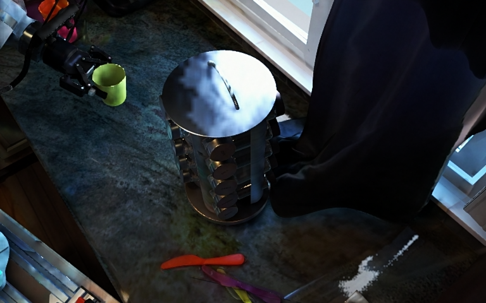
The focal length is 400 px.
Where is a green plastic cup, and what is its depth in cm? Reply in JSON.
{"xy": [107, 76], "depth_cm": 99.2}
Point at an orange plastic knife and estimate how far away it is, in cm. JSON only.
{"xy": [185, 259], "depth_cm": 82.7}
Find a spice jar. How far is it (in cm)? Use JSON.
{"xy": [215, 146], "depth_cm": 60.9}
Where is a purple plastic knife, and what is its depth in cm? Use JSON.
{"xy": [207, 271], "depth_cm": 80.7}
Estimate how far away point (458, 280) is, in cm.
78.4
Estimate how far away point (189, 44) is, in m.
1.180
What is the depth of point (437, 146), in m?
0.636
